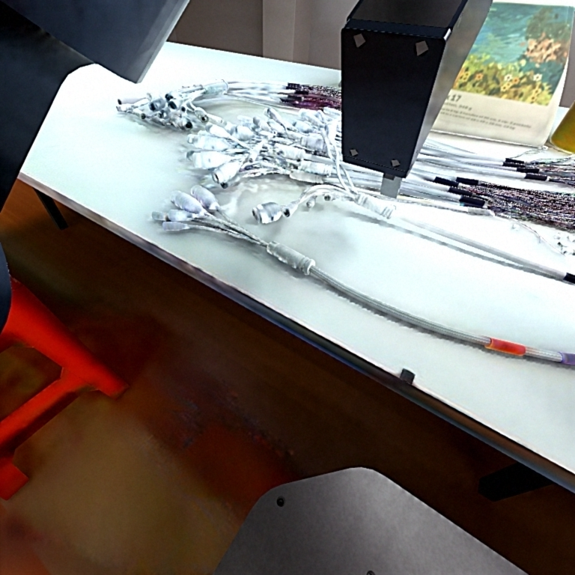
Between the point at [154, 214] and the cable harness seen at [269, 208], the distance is 12.8 cm.
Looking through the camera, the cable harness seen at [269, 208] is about 32.4 cm away.
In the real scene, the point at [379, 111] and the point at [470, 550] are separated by 54.6 cm, point to point.
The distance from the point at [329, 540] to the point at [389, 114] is 49.2 cm.
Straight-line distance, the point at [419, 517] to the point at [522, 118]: 73.5 cm.
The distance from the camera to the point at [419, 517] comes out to 40.7 cm.
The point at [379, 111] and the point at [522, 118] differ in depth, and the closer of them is the point at [379, 111].
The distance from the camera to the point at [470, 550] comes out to 38.5 cm.
